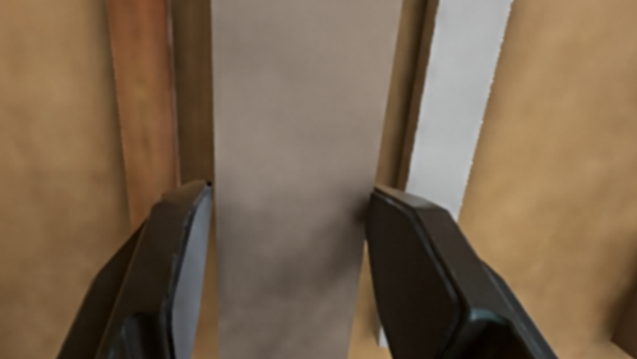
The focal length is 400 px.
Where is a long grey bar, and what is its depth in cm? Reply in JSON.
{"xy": [461, 10], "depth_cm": 10.7}
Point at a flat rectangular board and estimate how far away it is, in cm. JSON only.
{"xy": [313, 3], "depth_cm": 8.3}
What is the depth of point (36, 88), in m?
0.123
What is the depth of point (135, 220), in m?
0.131
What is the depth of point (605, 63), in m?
0.121
